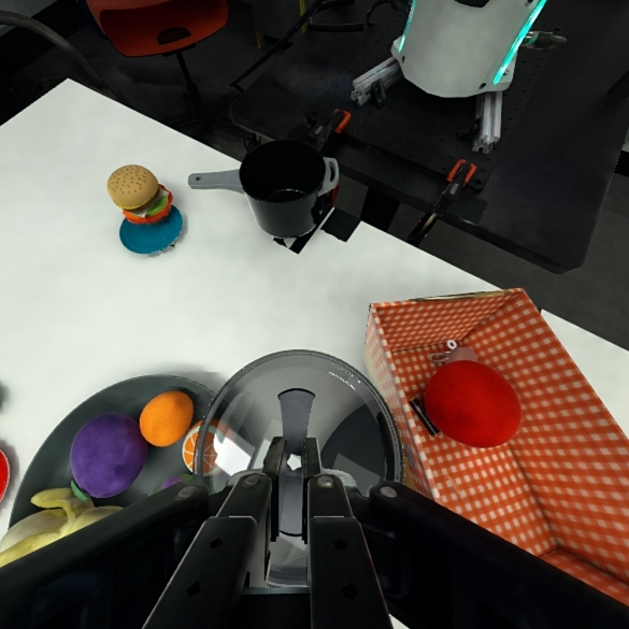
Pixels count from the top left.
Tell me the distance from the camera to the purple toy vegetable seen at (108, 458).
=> Maybe 22.6 centimetres.
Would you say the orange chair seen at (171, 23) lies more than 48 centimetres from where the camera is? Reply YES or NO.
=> YES
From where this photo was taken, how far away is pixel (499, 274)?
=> 124.3 centimetres from the camera.
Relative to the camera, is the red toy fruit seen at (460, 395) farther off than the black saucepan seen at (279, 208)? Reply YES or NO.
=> NO
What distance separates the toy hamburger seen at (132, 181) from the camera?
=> 32.3 centimetres or so.
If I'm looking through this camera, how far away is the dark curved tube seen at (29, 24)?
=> 75.9 centimetres or so.
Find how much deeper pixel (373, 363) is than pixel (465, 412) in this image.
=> About 3.9 centimetres.
